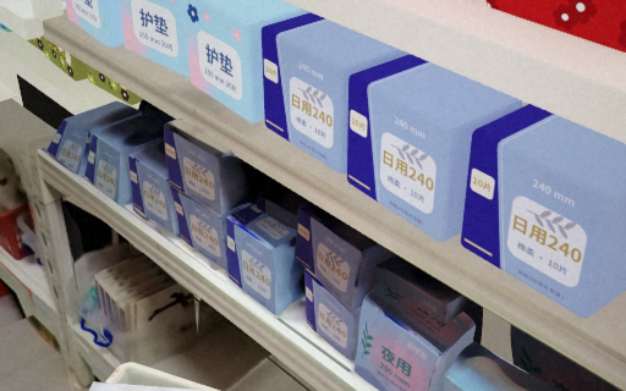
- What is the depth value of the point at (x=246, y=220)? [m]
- 1.28 meters.
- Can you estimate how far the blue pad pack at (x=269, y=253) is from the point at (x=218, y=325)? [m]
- 0.71 meters.
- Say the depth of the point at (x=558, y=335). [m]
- 0.89 meters.
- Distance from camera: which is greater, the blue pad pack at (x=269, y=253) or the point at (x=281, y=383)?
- The point at (x=281, y=383).
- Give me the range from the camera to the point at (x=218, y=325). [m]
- 1.88 meters.
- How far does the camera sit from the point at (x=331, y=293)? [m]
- 1.18 meters.
